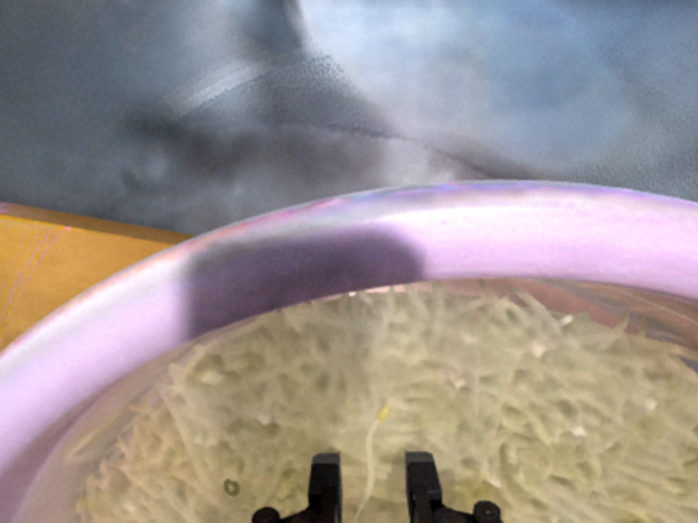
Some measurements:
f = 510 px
(1) I'd like the distance from the camera to the surface at [37, 211]. Tell me briefly.
Solution: It's 9.1 in away.
(2) At what distance from the camera does the surface at [98, 356] appear? Tell me briefly.
Solution: Roughly 4.1 in from the viewpoint.
(3) What's the camera's distance to the surface at [524, 132]? Tell me briefly.
Solution: Depth: 9.0 in.
